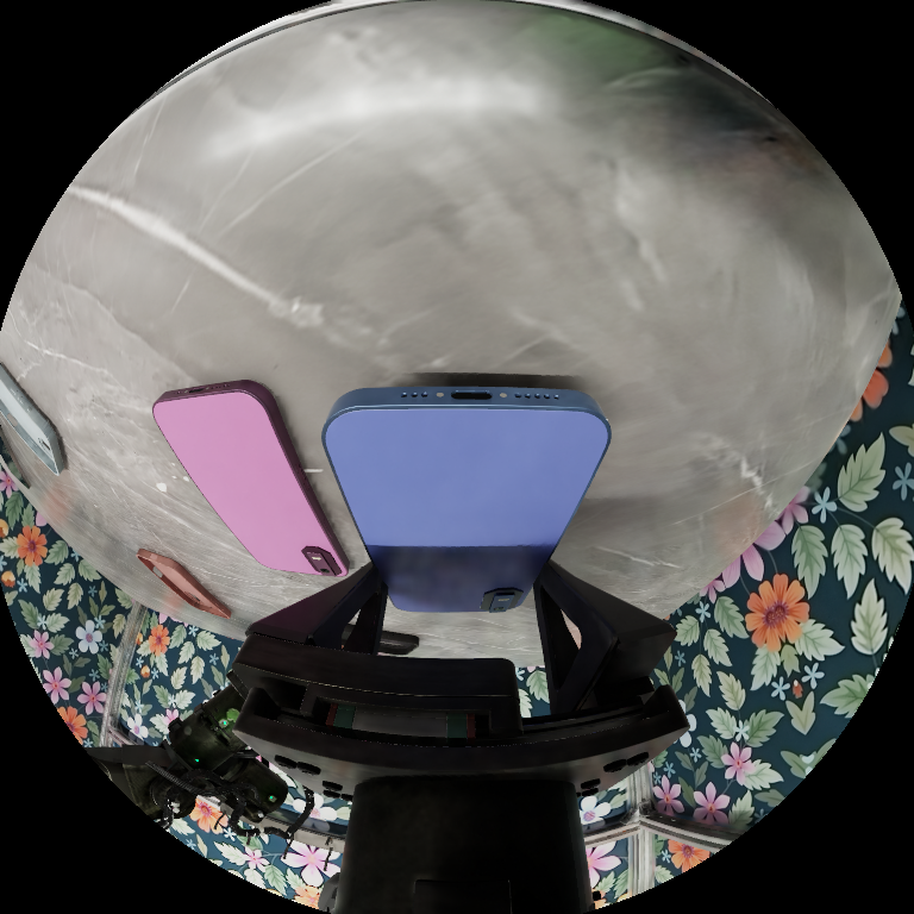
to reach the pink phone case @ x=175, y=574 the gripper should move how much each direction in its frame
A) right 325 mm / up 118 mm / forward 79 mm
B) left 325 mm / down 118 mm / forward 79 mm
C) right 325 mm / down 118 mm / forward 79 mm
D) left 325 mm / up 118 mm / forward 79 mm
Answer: B)
